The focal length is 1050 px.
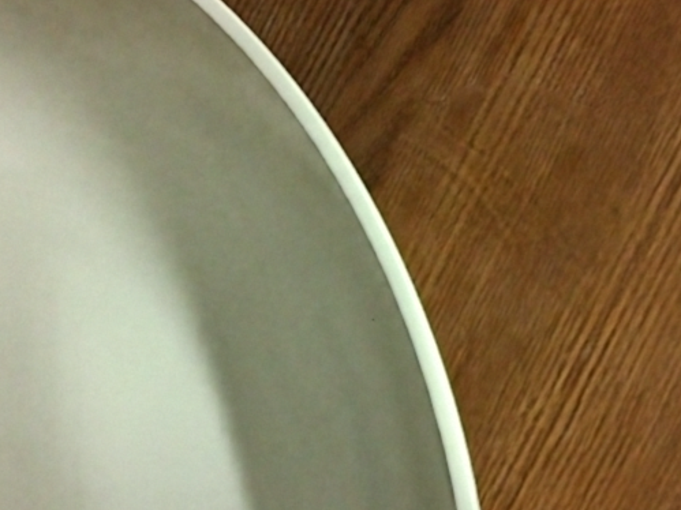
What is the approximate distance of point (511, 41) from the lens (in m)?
0.29

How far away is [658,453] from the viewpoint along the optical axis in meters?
0.26

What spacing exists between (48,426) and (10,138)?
1.88 inches

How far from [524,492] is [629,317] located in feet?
0.17

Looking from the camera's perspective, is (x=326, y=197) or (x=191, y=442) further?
(x=191, y=442)

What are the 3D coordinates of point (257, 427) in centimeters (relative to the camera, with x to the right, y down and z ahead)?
(-1.2, 2.6, 15.5)

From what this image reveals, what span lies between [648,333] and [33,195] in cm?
16.3

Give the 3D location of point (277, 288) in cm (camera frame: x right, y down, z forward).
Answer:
(-0.9, 0.5, 15.2)

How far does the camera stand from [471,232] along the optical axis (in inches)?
11.29

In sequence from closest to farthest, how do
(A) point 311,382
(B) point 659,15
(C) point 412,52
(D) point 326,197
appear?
(D) point 326,197 < (A) point 311,382 < (B) point 659,15 < (C) point 412,52

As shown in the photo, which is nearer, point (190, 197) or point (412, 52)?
point (190, 197)

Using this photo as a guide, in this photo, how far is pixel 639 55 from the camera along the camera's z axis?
0.28 metres

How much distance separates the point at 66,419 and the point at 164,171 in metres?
0.04

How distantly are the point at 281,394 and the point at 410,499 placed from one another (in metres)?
0.03

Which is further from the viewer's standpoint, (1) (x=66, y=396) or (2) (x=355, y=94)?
(2) (x=355, y=94)

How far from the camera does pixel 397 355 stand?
13.0 centimetres

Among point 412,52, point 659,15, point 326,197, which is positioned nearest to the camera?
point 326,197

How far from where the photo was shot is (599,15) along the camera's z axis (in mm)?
285

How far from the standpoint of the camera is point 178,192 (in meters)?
0.16

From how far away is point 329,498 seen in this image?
147mm

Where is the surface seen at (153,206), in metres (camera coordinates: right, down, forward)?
(-0.029, -0.008, 0.163)

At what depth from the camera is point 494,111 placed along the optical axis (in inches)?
11.41

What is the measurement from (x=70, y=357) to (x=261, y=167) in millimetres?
49
